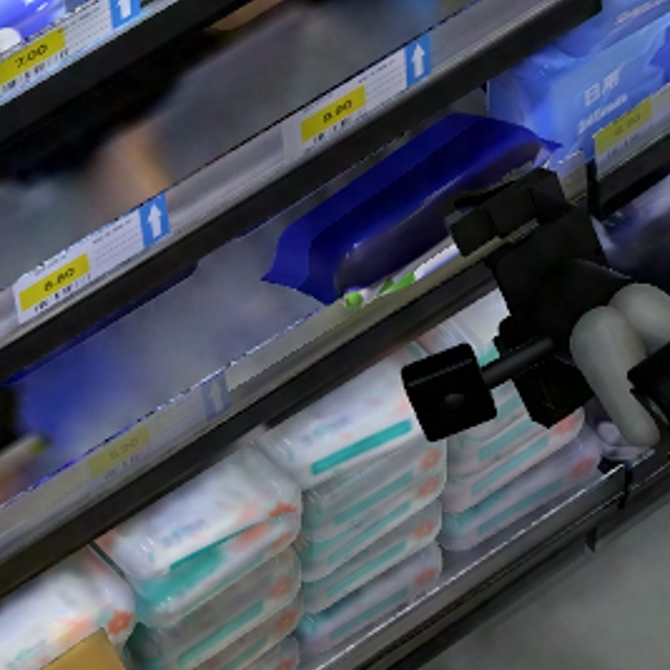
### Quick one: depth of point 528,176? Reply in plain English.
The depth is 7.5 feet.

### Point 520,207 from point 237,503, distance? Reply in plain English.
Best guess: 0.9 feet.

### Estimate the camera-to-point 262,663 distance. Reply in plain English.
Roughly 8.4 feet.

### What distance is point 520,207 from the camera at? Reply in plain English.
It's roughly 7.5 feet from the lens.

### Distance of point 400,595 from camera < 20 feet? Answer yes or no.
Yes.

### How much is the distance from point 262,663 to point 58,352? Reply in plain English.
Roughly 1.0 feet.

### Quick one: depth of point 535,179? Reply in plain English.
Maybe 7.5 feet.

